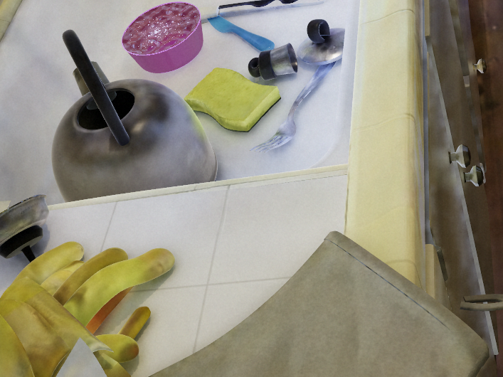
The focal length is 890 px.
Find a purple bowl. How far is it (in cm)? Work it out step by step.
Location: (161, 38)
Edge pixels: (128, 53), (201, 23)
Span in the image = √((201 − 128)² + (53 − 23)²) = 79 px
Actual span ≈ 11.2 cm
Depth = focal length × actual span / span in the image = 890 × 11.2 / 79 = 126.2 cm
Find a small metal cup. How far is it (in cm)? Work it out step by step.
Location: (277, 63)
Edge pixels: (248, 69), (295, 57)
Span in the image = √((295 − 248)² + (69 − 57)²) = 49 px
Actual span ≈ 6.6 cm
Depth = focal length × actual span / span in the image = 890 × 6.6 / 49 = 119.9 cm
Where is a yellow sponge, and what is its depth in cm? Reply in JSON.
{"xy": [232, 98], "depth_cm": 115.0}
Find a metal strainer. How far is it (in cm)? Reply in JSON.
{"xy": [23, 225], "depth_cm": 77.4}
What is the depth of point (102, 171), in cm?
99.5
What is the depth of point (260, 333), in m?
0.63
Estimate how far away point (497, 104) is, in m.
2.08
